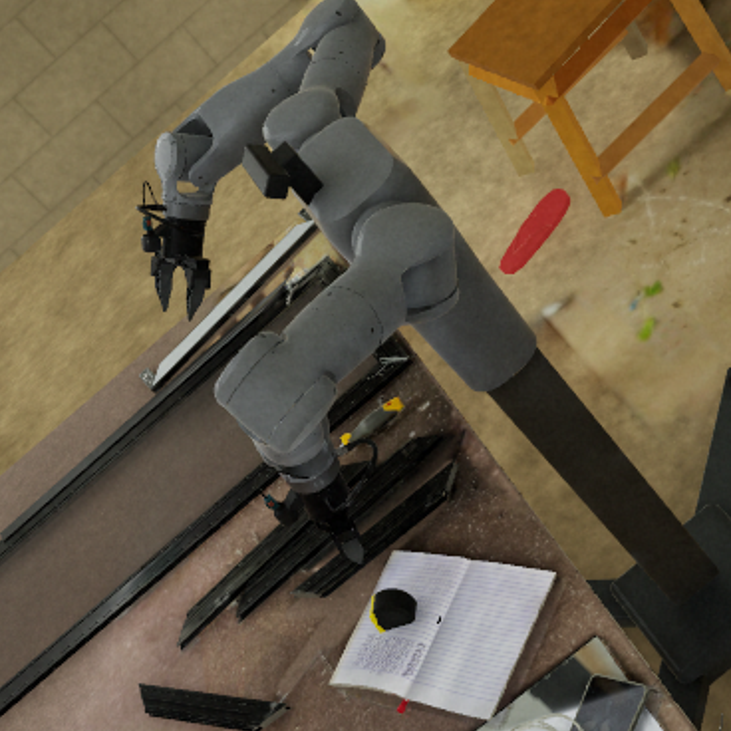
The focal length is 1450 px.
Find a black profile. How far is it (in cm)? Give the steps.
Location: (410, 509)
Endpoints: (305, 597), (454, 476)
Apparent size = √((454 - 305)² + (597 - 476)²) = 192 px
Physical size ≈ 28.1 cm
Distance from the camera = focal length × physical size / apparent size = 1450 × 28.1 / 192 = 212.2 cm
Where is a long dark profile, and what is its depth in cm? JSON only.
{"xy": [279, 537], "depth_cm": 221.8}
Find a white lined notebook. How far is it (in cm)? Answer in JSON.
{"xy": [473, 608], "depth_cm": 191.0}
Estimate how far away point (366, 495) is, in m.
2.161
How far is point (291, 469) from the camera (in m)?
1.952
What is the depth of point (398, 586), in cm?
201.3
